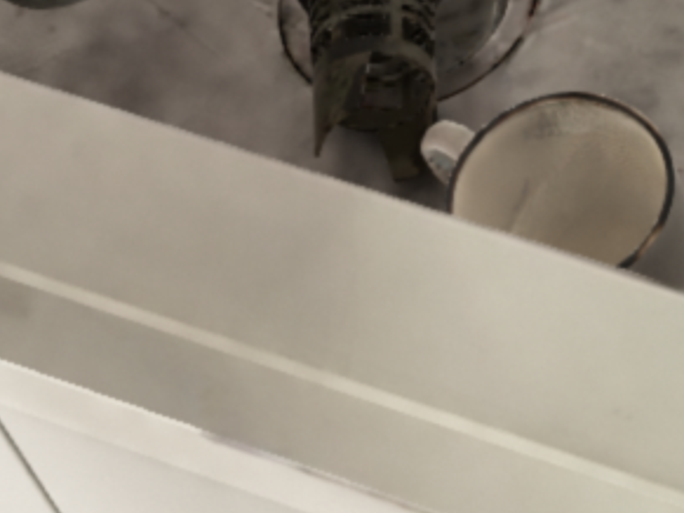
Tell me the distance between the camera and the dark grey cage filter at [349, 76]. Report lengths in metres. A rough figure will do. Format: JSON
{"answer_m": 2.1}
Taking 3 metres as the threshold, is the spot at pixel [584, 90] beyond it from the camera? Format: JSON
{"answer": false}
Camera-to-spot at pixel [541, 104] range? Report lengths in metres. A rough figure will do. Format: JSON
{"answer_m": 2.0}
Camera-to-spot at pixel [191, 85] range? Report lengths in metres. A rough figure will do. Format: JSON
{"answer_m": 2.2}
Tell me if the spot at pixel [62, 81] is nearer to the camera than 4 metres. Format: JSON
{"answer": true}
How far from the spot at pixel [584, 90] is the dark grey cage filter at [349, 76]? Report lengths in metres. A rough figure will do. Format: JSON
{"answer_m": 0.1}
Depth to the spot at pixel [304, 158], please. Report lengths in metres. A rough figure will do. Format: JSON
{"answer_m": 2.1}
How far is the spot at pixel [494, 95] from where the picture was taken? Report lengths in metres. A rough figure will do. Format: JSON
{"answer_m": 2.1}
